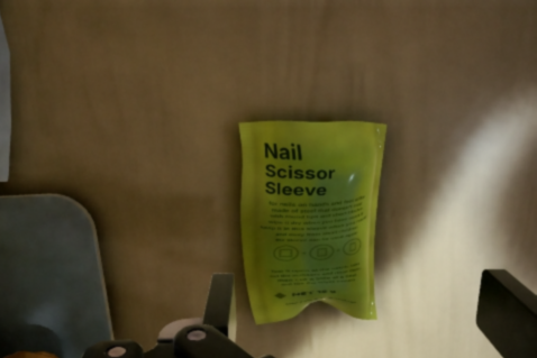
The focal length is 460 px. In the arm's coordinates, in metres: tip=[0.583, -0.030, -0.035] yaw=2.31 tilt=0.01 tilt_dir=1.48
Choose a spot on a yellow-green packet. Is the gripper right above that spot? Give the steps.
Yellow-green packet: pixel (310, 196)
Spot straight below the gripper: (331, 241)
Gap right in the image ≈ -0.010 m
Gap up in the image ≈ 0.021 m
Image right, in the arm's axes = (cos(yaw), sin(yaw)) = (cos(2.31), sin(2.31)) = (-0.674, 0.739)
Image up, in the arm's axes = (-sin(yaw), cos(yaw)) = (-0.739, -0.674)
Move = gap right · image right + gap up · image up = -0.010 · (-0.674, 0.739) + 0.021 · (-0.739, -0.674) = (-0.009, -0.022) m
New position = tip + move = (0.583, -0.030) + (-0.009, -0.022) = (0.574, -0.052) m
Distance to move = √((-0.009)² + (-0.022)²) = 0.024 m
Lined up (within 0.02 m)? 0.024 ≥ 0.02, so no
